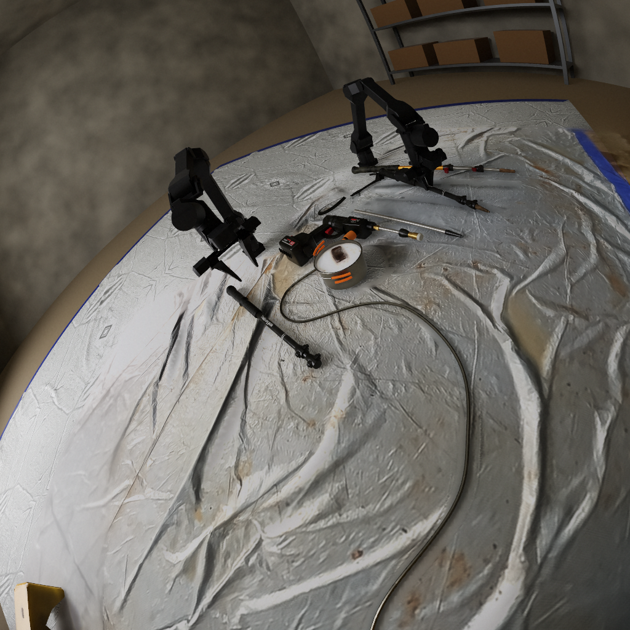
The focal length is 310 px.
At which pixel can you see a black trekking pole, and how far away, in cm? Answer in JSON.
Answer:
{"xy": [249, 306], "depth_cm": 82.0}

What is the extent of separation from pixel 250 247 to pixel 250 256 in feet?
0.066

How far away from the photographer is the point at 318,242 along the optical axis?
0.910m

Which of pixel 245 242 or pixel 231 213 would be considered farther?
pixel 231 213

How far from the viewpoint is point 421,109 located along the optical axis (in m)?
1.536

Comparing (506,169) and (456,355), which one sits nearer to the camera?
(456,355)

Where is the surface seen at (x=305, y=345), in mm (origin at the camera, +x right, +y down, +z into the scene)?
(-20, 65, 654)

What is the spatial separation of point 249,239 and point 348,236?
29.0 centimetres

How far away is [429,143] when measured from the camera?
2.303 feet

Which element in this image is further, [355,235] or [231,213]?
[231,213]

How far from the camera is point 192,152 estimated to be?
71.6cm

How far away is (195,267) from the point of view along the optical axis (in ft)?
2.054

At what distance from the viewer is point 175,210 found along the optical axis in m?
0.541

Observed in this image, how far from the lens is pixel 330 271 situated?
0.721 m

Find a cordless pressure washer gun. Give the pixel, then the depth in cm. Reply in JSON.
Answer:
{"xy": [296, 249], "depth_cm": 84.4}

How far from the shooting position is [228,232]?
59.4 centimetres

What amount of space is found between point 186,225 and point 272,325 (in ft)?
1.028

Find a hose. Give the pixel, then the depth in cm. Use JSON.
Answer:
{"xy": [433, 536], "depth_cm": 33.3}

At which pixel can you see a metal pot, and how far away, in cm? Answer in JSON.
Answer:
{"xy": [339, 271], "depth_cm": 69.7}

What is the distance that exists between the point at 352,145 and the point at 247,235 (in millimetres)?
728

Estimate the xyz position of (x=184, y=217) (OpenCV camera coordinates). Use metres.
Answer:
(-0.257, -0.192, 0.546)
